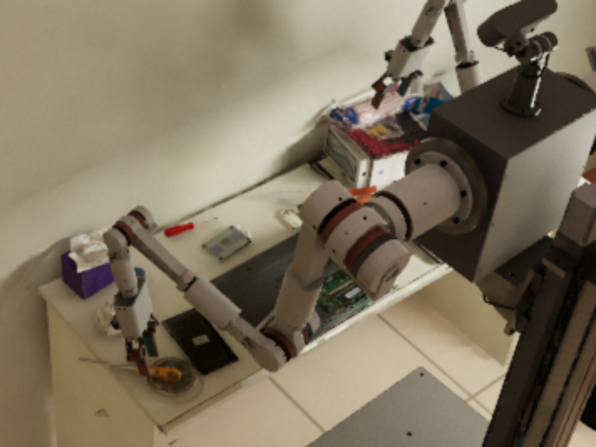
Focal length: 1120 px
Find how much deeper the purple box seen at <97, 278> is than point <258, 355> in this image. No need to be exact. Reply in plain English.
The purple box seen at <97, 278> is farther by 0.4 m.
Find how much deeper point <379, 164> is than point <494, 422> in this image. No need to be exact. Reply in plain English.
Point <379, 164> is farther by 0.6 m.
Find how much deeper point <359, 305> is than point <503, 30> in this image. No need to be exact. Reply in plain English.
Point <359, 305> is farther by 0.7 m.
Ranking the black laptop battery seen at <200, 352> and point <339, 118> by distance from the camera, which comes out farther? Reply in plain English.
Point <339, 118>, it's more distant.
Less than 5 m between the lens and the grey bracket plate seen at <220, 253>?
Yep.
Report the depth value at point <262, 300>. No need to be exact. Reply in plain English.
About 2.4 m from the camera.
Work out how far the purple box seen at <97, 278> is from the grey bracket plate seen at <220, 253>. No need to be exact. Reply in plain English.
About 0.3 m, straight-line.
